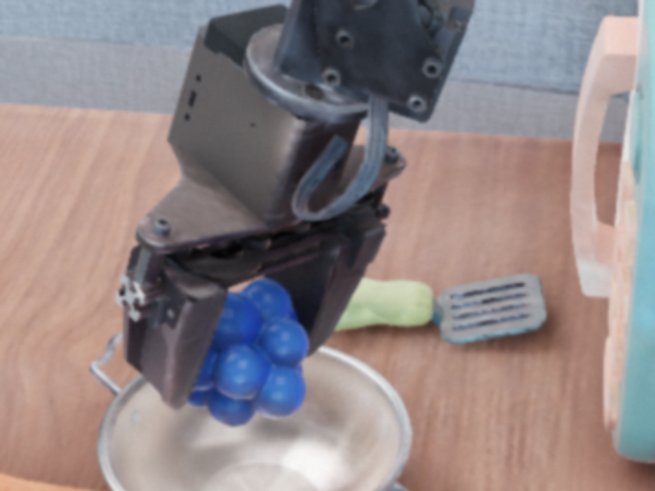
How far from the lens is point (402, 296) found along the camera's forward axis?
2.203 ft

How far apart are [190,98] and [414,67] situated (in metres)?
0.079

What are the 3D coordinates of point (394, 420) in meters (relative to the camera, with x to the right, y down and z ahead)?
(0.021, 0.055, 0.595)

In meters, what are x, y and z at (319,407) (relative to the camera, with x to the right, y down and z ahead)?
(-0.003, 0.054, 0.625)

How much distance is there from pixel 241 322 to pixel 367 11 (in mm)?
116

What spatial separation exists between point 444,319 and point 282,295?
127mm

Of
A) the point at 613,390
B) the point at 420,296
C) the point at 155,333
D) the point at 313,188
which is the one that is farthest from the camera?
the point at 420,296

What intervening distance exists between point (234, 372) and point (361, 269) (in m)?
0.055

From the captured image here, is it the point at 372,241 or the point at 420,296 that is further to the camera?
the point at 420,296

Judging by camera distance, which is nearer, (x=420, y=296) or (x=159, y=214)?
(x=159, y=214)

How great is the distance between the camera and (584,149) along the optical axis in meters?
0.609

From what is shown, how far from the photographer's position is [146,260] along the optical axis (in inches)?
20.24

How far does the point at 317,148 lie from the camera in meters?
0.518

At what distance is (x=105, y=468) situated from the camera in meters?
0.576

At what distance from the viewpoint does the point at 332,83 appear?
49.0 centimetres

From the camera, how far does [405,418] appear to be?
0.592 meters

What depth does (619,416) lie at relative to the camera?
0.594 m
